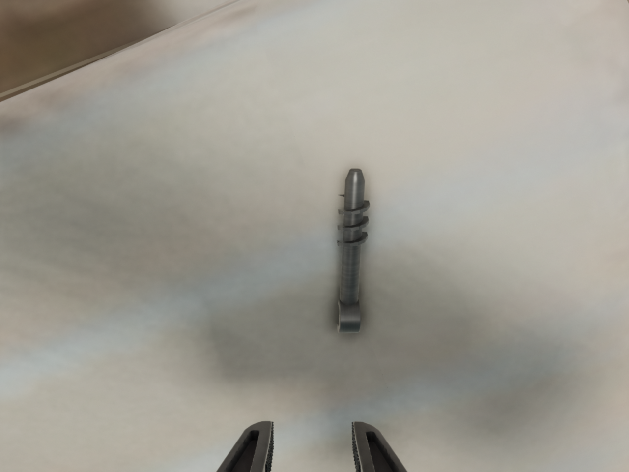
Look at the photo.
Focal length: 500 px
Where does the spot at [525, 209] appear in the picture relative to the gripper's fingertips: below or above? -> Above
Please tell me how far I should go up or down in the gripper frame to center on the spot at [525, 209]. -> Up by 2.8 inches
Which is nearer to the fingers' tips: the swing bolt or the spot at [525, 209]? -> The swing bolt
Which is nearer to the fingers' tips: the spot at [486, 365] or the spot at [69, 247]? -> The spot at [486, 365]
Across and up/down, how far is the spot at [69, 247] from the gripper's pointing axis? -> Left by 3.5 inches, up by 2.3 inches
